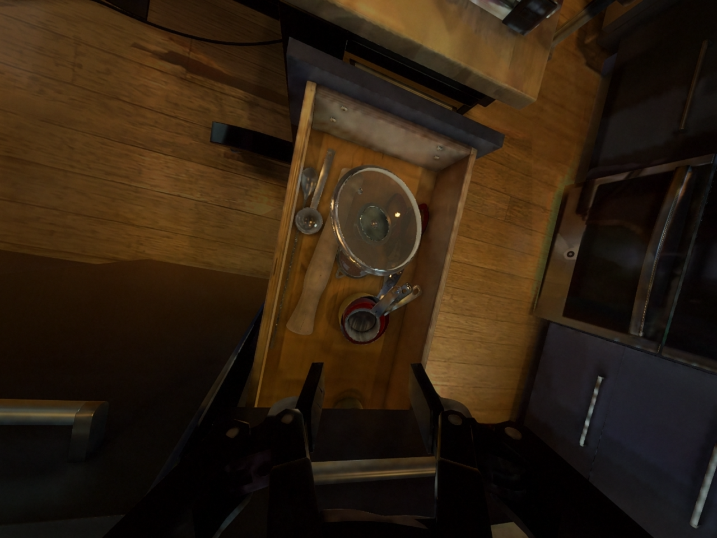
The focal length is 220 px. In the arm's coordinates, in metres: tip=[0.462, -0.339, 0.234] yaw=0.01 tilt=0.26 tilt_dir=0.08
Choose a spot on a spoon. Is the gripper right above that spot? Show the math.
Spoon: pixel (308, 176)
Where the gripper would land: (323, 289)
Offset right in the picture: about -0.020 m
Offset up in the picture: about 0.186 m
Picture right, in the arm's axes = (cos(yaw), sin(yaw)) = (cos(0.01), sin(0.01)) = (1.000, 0.010)
Picture up, in the arm's axes = (-sin(yaw), cos(yaw)) = (-0.010, 1.000)
Move = offset right * picture right + offset up * picture up = -0.020 * (1.000, 0.010) + 0.186 * (-0.010, 1.000) = (-0.022, 0.186) m
New position = tip + move = (0.462, -0.339) + (-0.022, 0.186) = (0.440, -0.153) m
Distance to move = sqrt((-0.022)^2 + 0.186^2) = 0.187 m
Lined up (within 0.02 m)? 0.187 >= 0.02, so no
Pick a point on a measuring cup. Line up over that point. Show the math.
Measuring cup: pixel (364, 322)
Where the gripper would land: (323, 289)
Offset right in the picture: about 0.070 m
Offset up in the picture: about -0.063 m
Picture right, in the arm's axes = (cos(yaw), sin(yaw)) = (cos(0.01), sin(0.01)) = (1.000, 0.010)
Picture up, in the arm's axes = (-sin(yaw), cos(yaw)) = (-0.010, 1.000)
Move = offset right * picture right + offset up * picture up = 0.070 * (1.000, 0.010) + (-0.063) * (-0.010, 1.000) = (0.071, -0.062) m
New position = tip + move = (0.462, -0.339) + (0.071, -0.062) = (0.533, -0.401) m
Distance to move = sqrt(0.071^2 + (-0.062)^2) = 0.094 m
Lined up before moving (within 0.02 m)? 0.094 >= 0.02, so no
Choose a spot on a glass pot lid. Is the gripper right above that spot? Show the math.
Glass pot lid: pixel (374, 229)
Where the gripper would land: (323, 289)
Offset right in the picture: about 0.083 m
Offset up in the picture: about 0.100 m
Picture right, in the arm's axes = (cos(yaw), sin(yaw)) = (cos(0.01), sin(0.01)) = (1.000, 0.010)
Picture up, in the arm's axes = (-sin(yaw), cos(yaw)) = (-0.010, 1.000)
Move = offset right * picture right + offset up * picture up = 0.083 * (1.000, 0.010) + 0.100 * (-0.010, 1.000) = (0.082, 0.101) m
New position = tip + move = (0.462, -0.339) + (0.082, 0.101) = (0.544, -0.238) m
Distance to move = sqrt(0.082^2 + 0.101^2) = 0.130 m
Lined up (within 0.02 m)? 0.130 >= 0.02, so no
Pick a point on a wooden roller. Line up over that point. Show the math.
Wooden roller: pixel (298, 325)
Where the gripper would land: (323, 289)
Offset right in the picture: about -0.043 m
Offset up in the picture: about -0.053 m
Picture right, in the arm's axes = (cos(yaw), sin(yaw)) = (cos(0.01), sin(0.01)) = (1.000, 0.010)
Picture up, in the arm's axes = (-sin(yaw), cos(yaw)) = (-0.010, 1.000)
Move = offset right * picture right + offset up * picture up = -0.043 * (1.000, 0.010) + (-0.053) * (-0.010, 1.000) = (-0.042, -0.053) m
New position = tip + move = (0.462, -0.339) + (-0.042, -0.053) = (0.420, -0.392) m
Distance to move = sqrt((-0.042)^2 + (-0.053)^2) = 0.068 m
Lined up before moving (within 0.02 m)? 0.068 >= 0.02, so no
